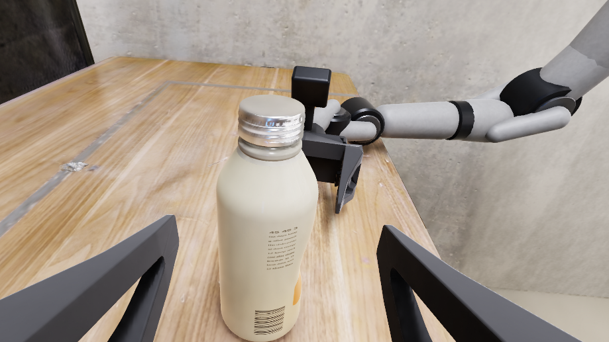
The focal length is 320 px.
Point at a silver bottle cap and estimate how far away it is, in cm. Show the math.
Position in the image: (276, 127)
Edges: (238, 120), (304, 120)
Size in the image = 304 - 238 = 66 px
Real size ≈ 3.7 cm
Depth = focal length × real size / size in the image = 320 × 3.7 / 66 = 17.9 cm
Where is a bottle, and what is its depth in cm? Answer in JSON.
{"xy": [269, 178], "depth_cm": 18.0}
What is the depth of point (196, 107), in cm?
67.5
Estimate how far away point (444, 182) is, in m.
1.16
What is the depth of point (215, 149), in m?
0.52
